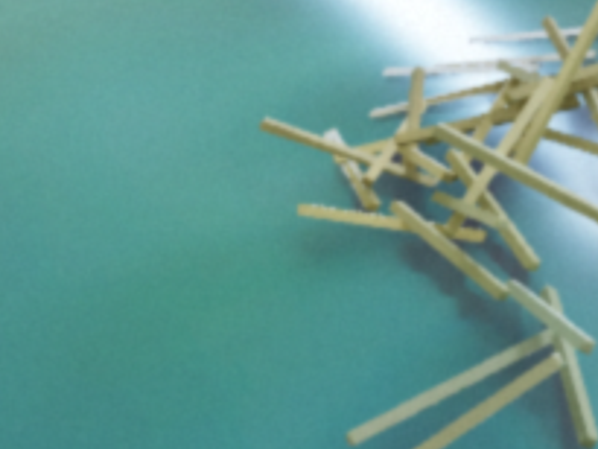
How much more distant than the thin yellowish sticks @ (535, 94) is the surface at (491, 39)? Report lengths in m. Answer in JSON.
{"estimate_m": 0.037}
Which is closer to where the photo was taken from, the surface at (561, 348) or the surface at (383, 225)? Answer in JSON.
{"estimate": "surface at (561, 348)"}
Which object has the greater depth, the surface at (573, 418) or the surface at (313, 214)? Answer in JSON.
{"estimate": "surface at (313, 214)"}
